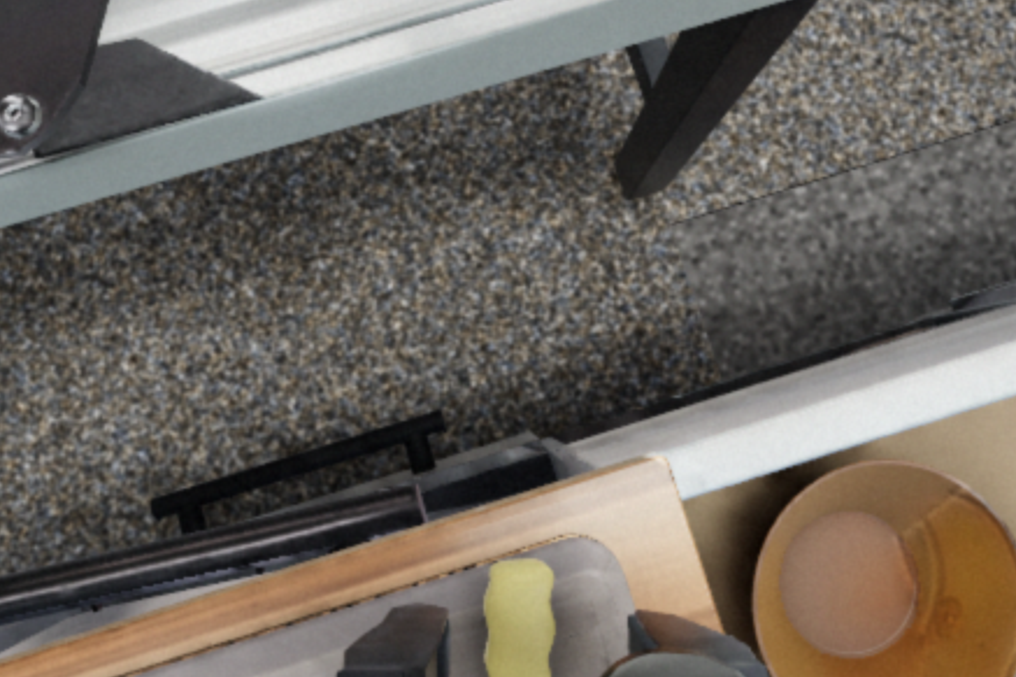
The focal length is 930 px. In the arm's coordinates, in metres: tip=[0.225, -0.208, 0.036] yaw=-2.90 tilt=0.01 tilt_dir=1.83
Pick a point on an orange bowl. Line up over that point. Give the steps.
Orange bowl: pixel (919, 575)
Going straight down, the gripper lands at: (538, 663)
Gap right in the image ≈ 0.132 m
Gap up in the image ≈ -0.003 m
Image right, in the arm's axes = (cos(yaw), sin(yaw)) = (cos(-2.90), sin(-2.90)) = (-0.971, -0.239)
Image up, in the arm's axes = (-sin(yaw), cos(yaw)) = (0.239, -0.971)
Move = gap right * image right + gap up * image up = 0.132 * (-0.971, -0.239) + (-0.003) * (0.239, -0.971) = (-0.129, -0.029) m
Goal = tip + move = (0.225, -0.208) + (-0.129, -0.029) = (0.096, -0.237) m
Length of the move = sqrt((-0.129)^2 + (-0.029)^2) = 0.132 m
Lined up to begin with (within 0.02 m)? 0.132 >= 0.02, so no
